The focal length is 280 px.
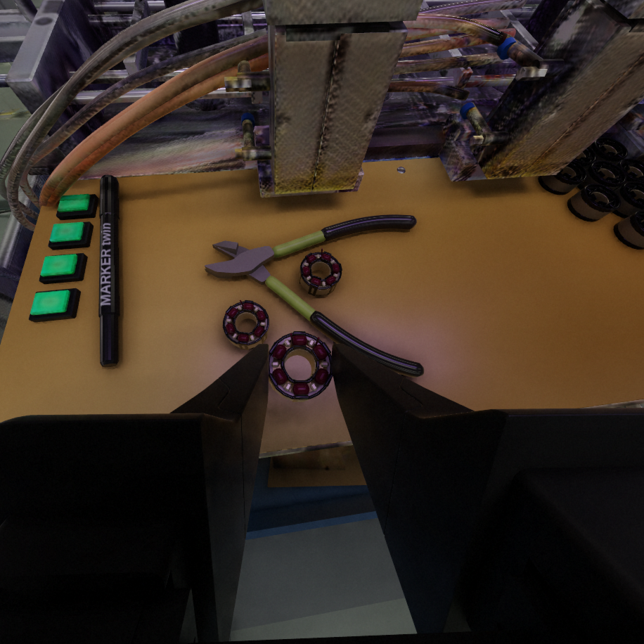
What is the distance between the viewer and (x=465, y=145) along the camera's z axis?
224 mm

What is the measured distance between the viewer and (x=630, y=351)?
0.210 metres

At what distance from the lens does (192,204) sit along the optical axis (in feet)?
0.613

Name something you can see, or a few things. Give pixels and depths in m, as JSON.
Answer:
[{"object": "wound stator coil", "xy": [320, 377], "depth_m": 0.111}, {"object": "green push buttons", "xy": [64, 299], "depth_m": 0.143}]

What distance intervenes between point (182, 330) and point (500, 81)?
0.998 feet

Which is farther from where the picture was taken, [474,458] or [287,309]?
[287,309]

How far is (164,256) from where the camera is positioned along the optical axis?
17.1cm

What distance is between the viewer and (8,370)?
0.444ft

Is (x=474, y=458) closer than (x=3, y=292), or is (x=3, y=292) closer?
(x=474, y=458)

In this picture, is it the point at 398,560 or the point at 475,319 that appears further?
the point at 475,319

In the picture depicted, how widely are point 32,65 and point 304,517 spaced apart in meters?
0.976

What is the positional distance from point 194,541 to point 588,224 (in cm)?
31.7

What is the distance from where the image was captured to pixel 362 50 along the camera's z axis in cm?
11.0

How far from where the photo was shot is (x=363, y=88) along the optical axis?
0.412ft

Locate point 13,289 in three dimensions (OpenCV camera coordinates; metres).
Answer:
(-0.363, -0.042, 0.267)

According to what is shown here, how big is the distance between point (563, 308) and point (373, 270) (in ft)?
0.416

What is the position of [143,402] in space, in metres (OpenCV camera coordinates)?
(-0.101, 0.041, 0.145)

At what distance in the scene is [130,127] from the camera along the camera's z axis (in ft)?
0.428
